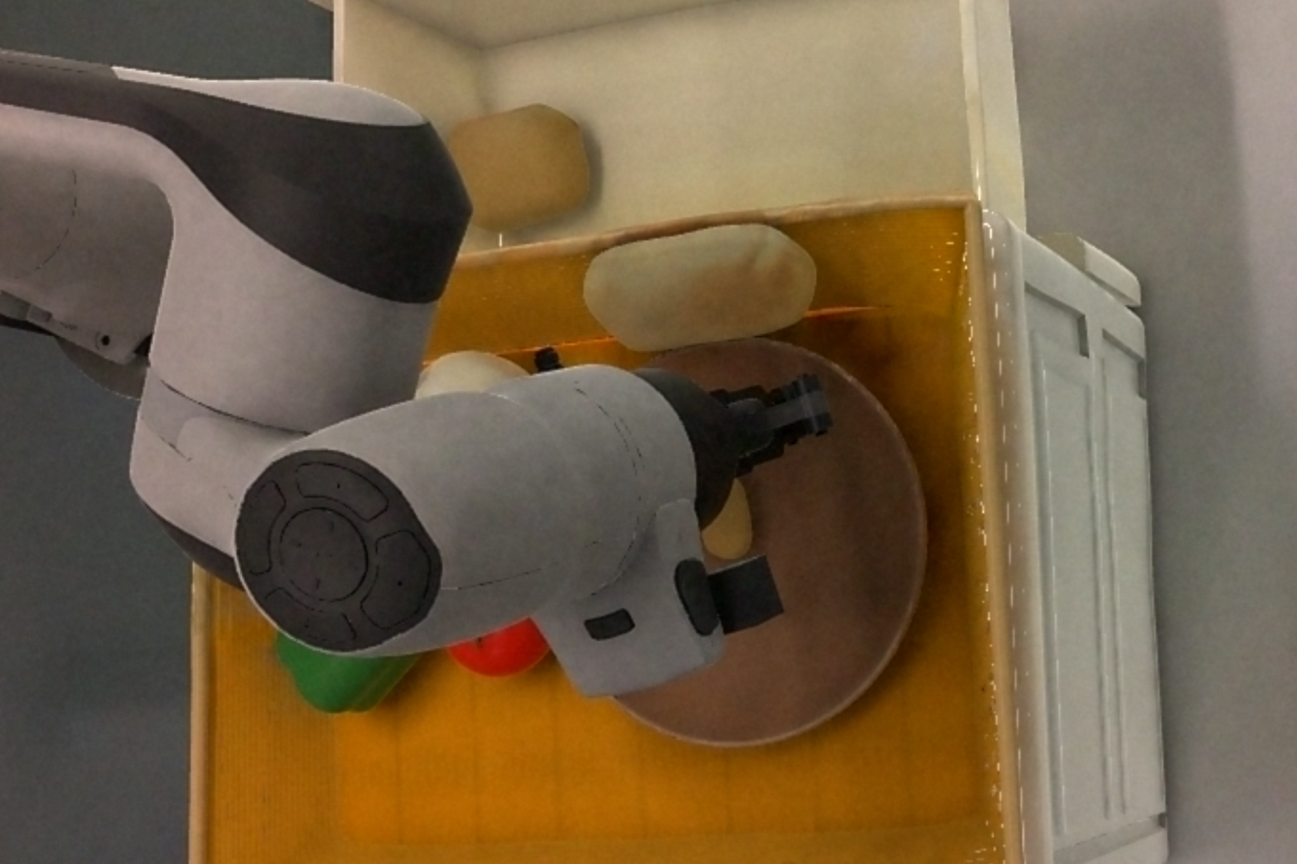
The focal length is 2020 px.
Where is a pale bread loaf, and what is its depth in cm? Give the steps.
Pixel: (636, 294)
Endpoints: (586, 304), (816, 269)
Span in the image = sqrt((816 - 586)**2 + (304 - 269)**2) = 233 px
Real span ~ 11.3 cm
Distance from the camera = focal length * real span / span in the image = 2020 * 11.3 / 233 = 98.0 cm
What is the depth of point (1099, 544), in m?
1.111
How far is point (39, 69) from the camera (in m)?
0.722
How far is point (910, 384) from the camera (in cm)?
97.6
